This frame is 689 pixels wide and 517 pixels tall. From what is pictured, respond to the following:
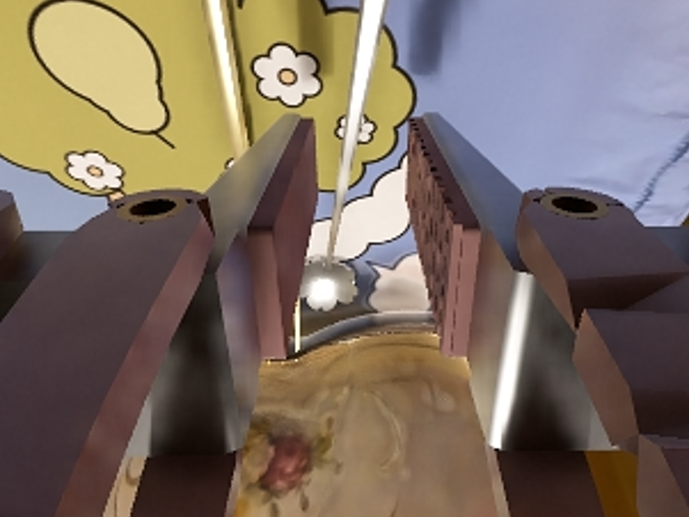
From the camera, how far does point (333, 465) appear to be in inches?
7.12

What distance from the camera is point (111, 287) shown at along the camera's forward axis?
32 mm

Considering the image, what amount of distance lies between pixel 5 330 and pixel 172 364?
0.063 ft

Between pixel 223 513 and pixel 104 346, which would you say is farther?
pixel 223 513

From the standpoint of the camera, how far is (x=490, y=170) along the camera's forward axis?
0.220 feet

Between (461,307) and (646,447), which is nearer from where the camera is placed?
(646,447)

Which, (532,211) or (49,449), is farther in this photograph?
(532,211)

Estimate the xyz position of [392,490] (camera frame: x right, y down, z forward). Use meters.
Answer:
(0.017, 0.078, 0.165)

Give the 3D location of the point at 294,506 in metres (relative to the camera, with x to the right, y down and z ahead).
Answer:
(-0.017, 0.088, 0.176)

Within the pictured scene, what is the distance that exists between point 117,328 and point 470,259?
0.038 metres

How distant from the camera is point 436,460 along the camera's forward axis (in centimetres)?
17.1

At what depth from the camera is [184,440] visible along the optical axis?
2.05 inches

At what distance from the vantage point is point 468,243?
0.054m

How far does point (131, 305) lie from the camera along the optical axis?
0.031 meters

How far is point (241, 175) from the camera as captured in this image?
67 mm

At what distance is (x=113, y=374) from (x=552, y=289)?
2.9 cm

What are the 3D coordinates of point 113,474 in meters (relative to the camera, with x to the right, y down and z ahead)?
(-0.011, 0.010, 0.024)

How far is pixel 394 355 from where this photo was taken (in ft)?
0.670

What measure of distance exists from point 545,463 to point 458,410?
0.475 ft
